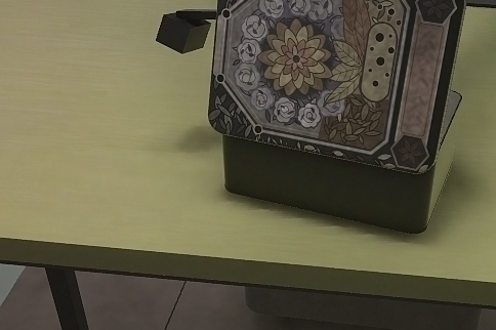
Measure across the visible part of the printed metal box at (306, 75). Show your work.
True size ≈ 17.2 cm
Endpoints: (212, 67), (450, 88)
Size in the image = sqrt((450 - 212)^2 + (88 - 67)^2) = 239 px
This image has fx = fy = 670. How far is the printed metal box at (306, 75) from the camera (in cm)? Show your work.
Distance = focal length * true size / size in the image = 670 * 17.2 / 239 = 48.2 cm
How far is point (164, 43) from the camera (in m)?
0.53
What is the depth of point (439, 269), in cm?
47.7
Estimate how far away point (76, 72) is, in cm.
72.0
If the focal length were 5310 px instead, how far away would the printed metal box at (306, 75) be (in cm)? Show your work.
Distance = focal length * true size / size in the image = 5310 * 17.2 / 239 = 382.1 cm
